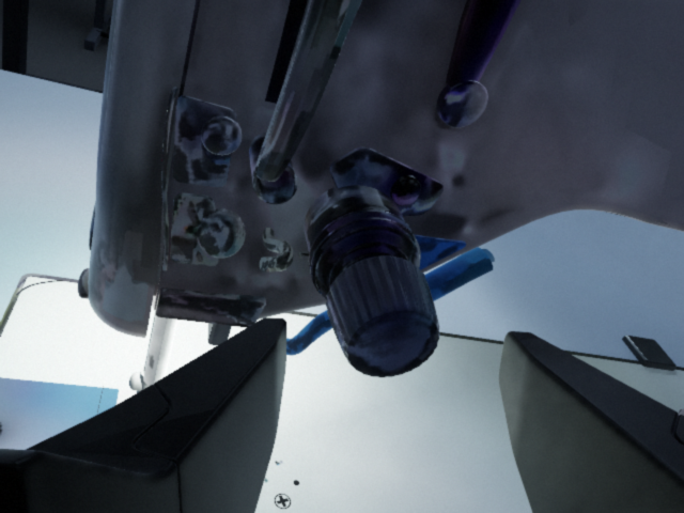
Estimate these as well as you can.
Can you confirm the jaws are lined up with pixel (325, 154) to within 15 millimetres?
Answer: no
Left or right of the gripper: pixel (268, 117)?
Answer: left
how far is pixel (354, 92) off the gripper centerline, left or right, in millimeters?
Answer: left: 8 millimetres
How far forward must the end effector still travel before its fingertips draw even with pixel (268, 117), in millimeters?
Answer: 32 millimetres
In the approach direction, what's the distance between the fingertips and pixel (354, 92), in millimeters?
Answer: 35 millimetres
